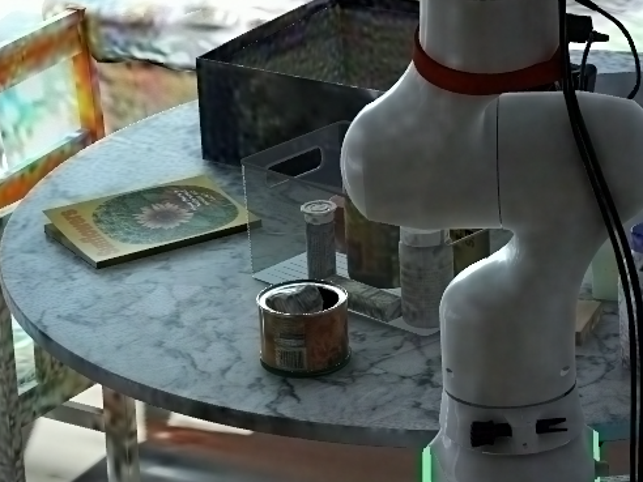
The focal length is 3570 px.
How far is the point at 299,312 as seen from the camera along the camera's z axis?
337.8cm

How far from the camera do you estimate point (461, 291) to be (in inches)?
113.97

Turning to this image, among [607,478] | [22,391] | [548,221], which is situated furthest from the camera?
[22,391]

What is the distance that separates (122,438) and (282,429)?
1.406 metres

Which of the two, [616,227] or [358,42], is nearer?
[616,227]

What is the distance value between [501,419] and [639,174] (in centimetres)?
23.5

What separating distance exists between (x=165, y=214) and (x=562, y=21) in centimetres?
105.7

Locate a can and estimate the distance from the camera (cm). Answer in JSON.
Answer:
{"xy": [290, 321], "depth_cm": 331.6}

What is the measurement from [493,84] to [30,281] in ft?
3.112

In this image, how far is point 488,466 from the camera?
2893 mm

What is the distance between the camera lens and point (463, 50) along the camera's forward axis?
275.1cm

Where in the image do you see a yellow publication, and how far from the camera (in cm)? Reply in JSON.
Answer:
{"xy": [188, 212], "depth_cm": 371.4}

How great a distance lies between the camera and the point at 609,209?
282.8 cm

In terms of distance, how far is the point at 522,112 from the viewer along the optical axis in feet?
9.300

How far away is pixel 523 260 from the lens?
112.44 inches

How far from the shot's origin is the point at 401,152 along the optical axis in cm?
282.4

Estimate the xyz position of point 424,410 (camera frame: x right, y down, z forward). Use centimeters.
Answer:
(9.4, 15.5, 325.7)

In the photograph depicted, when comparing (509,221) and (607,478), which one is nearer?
(509,221)

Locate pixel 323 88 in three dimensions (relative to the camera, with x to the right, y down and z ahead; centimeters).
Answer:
(0.2, -16.0, 374.8)
